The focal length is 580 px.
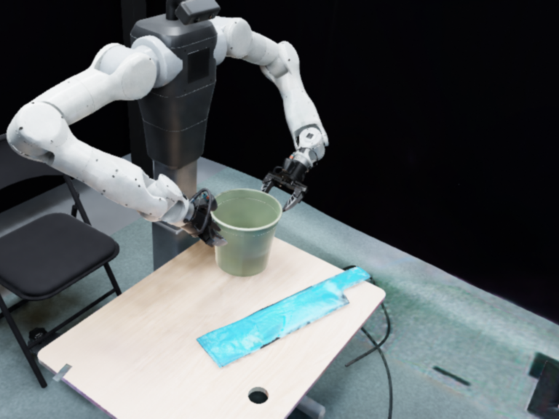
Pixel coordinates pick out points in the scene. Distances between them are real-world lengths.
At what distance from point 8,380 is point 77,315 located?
1.050 feet

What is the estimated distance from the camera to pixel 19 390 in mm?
2058

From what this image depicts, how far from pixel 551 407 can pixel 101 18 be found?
2509mm

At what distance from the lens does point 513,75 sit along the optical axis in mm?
2013

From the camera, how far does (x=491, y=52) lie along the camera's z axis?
6.731 ft

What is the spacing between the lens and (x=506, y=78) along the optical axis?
203.6 cm

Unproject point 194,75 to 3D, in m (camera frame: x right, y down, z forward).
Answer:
(-0.230, -0.364, 1.572)

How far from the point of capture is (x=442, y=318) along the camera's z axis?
2541 millimetres

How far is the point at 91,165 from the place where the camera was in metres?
1.299

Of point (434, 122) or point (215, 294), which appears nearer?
point (215, 294)

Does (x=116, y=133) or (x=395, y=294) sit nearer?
(x=395, y=294)

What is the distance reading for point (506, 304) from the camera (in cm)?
265.7

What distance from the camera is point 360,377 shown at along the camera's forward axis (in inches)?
87.85

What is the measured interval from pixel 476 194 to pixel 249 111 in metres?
1.196

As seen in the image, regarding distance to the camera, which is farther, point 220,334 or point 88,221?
point 88,221

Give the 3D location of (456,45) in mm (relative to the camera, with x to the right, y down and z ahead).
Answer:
(654, -606, 2133)

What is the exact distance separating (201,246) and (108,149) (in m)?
1.419

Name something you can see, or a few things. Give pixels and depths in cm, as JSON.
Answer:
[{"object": "flat blue sheet", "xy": [286, 322], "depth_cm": 160.3}, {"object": "folding chair", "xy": [69, 253], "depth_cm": 202.2}]
